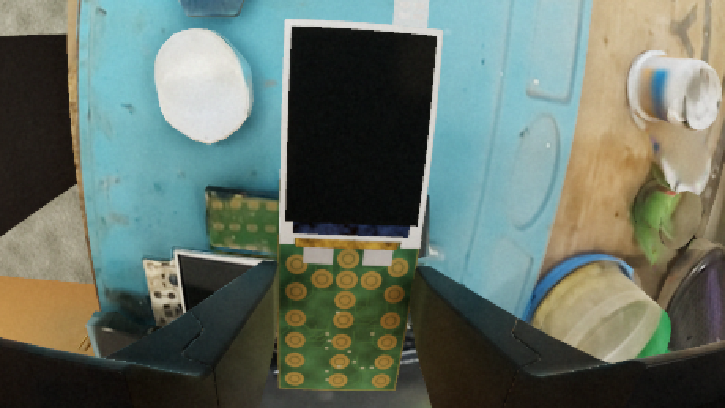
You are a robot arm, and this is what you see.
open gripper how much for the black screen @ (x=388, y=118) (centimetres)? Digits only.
3.2
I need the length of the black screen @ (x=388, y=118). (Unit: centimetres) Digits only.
4.7
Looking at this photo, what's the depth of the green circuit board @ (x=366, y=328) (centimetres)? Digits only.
11.0
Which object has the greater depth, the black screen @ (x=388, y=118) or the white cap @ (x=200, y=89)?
white cap
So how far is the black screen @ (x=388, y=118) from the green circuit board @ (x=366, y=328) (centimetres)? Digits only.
5.4
